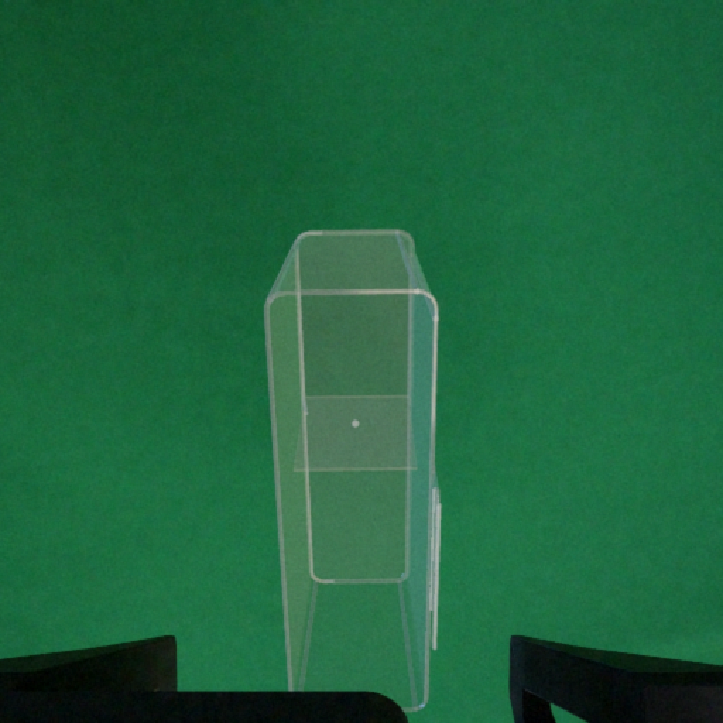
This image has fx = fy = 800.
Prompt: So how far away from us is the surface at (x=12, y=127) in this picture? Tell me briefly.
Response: About 25.4 centimeters from the camera.

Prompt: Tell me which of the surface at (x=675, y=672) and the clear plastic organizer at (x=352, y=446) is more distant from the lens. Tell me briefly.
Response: I'd go with the clear plastic organizer at (x=352, y=446).

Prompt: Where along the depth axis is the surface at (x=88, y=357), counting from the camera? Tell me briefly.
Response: 28.6 centimeters.

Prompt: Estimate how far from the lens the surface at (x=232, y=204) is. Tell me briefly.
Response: The surface at (x=232, y=204) sits about 26.4 centimeters away.

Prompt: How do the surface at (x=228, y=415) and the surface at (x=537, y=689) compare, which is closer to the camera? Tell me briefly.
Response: Looks like the surface at (x=537, y=689).

